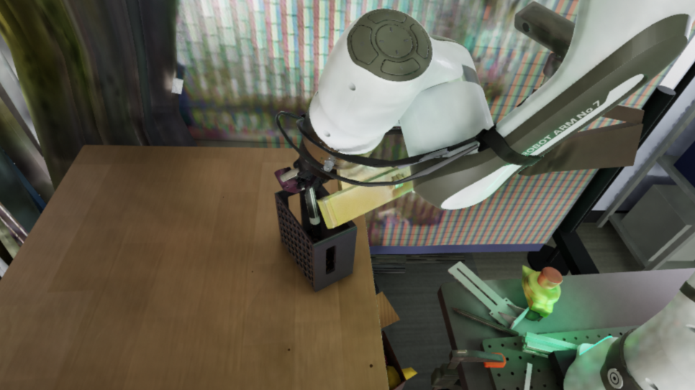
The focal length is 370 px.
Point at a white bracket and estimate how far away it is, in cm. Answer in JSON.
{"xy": [501, 314], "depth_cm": 72.6}
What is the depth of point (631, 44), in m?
0.24
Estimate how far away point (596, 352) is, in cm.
57.8
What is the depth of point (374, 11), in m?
0.31
